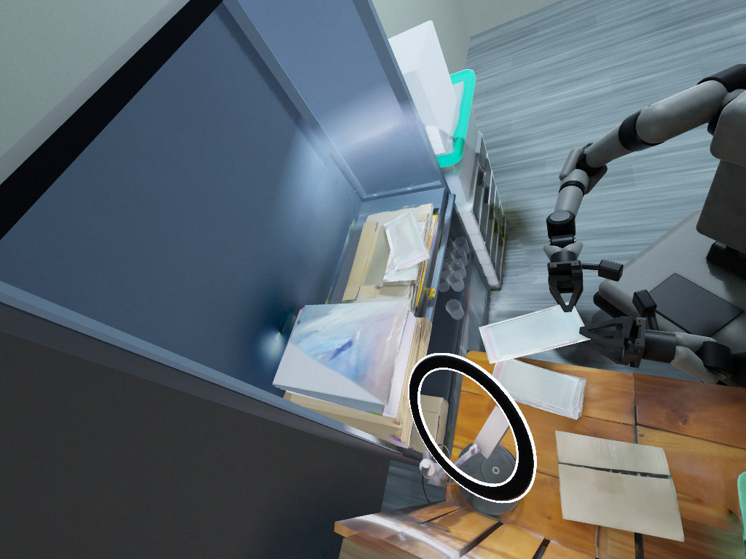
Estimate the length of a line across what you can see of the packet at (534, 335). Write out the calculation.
True size ≈ 9.0 cm
Endpoints: (529, 313), (539, 352)
Size in pixels = sqrt((539 - 529)^2 + (352 - 313)^2) = 40 px
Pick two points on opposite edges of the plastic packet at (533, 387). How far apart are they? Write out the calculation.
True size ≈ 9.1 cm
Endpoints: (530, 400), (539, 367)
Size in pixels = sqrt((539 - 530)^2 + (400 - 367)^2) = 34 px
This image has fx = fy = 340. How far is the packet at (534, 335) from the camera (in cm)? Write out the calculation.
Distance = focal length * true size / size in pixels = 340 * 9.0 / 40 = 76.5 cm
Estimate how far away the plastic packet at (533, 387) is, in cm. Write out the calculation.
Distance = focal length * true size / size in pixels = 340 * 9.1 / 34 = 91.0 cm
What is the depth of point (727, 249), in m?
1.026
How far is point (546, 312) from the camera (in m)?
0.760
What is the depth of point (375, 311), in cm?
76.1
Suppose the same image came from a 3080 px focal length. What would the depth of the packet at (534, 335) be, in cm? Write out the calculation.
Distance = focal length * true size / size in pixels = 3080 * 9.0 / 40 = 693.0 cm
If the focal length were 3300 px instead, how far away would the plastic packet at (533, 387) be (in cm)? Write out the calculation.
Distance = focal length * true size / size in pixels = 3300 * 9.1 / 34 = 883.2 cm
